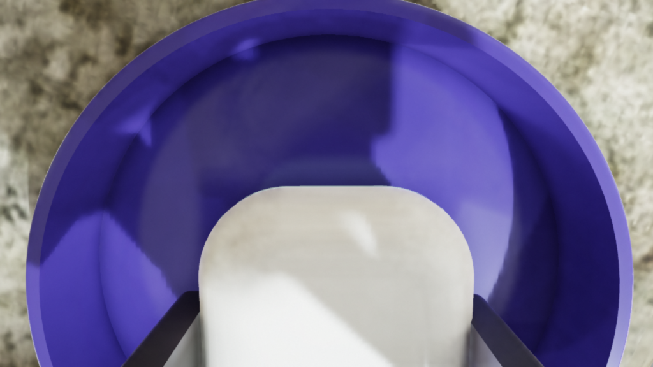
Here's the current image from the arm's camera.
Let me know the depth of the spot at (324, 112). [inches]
3.6 in, roughly.
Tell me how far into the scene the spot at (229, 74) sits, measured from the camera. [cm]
9.1 cm from the camera.
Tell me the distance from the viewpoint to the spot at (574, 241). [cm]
Estimated at 8.9 cm.
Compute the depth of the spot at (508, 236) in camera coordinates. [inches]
Around 3.8 in.
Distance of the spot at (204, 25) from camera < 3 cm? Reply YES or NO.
NO.
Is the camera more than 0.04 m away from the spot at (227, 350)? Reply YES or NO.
YES.
